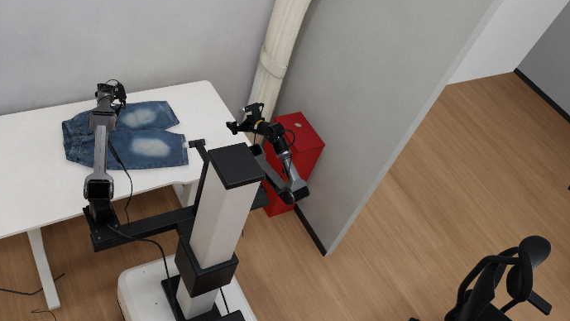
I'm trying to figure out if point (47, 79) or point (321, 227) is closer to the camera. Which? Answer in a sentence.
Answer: Between point (47, 79) and point (321, 227), the one closer to the camera is point (47, 79).
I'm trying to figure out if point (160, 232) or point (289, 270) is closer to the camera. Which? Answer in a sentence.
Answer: Between point (160, 232) and point (289, 270), the one closer to the camera is point (160, 232).
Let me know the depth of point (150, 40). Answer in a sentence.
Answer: The range from the camera to point (150, 40) is 2.30 m.
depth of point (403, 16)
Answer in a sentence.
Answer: The estimated depth of point (403, 16) from the camera is 2.05 m.
